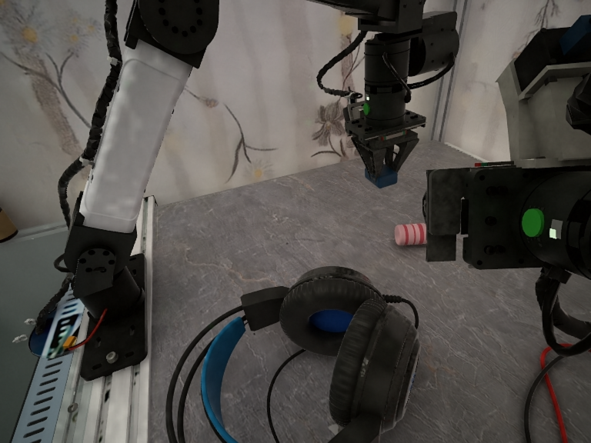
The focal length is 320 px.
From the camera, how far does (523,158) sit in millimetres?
198

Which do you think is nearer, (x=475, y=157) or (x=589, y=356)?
(x=589, y=356)

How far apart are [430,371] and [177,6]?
421mm

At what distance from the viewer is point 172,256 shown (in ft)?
1.724

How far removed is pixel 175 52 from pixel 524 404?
18.29 inches

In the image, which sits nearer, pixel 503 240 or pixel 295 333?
pixel 503 240

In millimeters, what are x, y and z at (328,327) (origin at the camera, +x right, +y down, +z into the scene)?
(36, 115, 344)

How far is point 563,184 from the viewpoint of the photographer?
170 mm

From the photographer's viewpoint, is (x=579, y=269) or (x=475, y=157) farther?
(x=475, y=157)

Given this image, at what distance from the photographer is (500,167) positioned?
20.2cm

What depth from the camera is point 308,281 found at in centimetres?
31.3

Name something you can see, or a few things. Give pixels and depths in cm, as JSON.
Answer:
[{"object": "black headphones", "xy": [338, 327], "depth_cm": 34.2}, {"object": "striped bottle", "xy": [403, 234], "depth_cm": 48.1}]

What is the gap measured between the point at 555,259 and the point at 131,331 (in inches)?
16.98

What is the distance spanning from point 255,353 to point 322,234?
0.770ft

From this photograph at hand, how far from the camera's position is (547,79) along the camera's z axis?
0.186 meters

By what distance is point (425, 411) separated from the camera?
305 mm

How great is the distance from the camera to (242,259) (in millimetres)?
505

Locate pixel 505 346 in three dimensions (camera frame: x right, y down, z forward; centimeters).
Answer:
(23.4, 13.9, 35.2)
